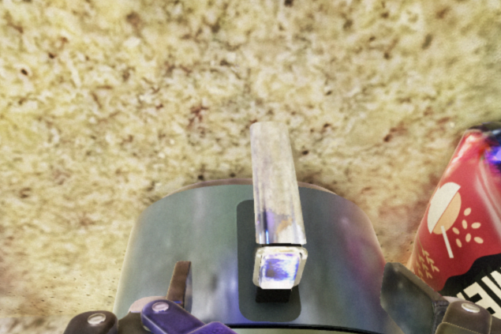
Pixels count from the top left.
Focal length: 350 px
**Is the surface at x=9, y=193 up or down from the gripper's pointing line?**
down

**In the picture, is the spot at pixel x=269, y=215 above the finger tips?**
yes

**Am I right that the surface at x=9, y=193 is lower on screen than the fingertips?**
no

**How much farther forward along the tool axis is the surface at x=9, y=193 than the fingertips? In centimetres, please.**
22.5cm

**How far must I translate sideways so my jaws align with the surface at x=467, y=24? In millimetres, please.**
right: 156mm

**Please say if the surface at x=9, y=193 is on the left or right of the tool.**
left

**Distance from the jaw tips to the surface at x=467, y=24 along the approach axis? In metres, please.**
0.130m

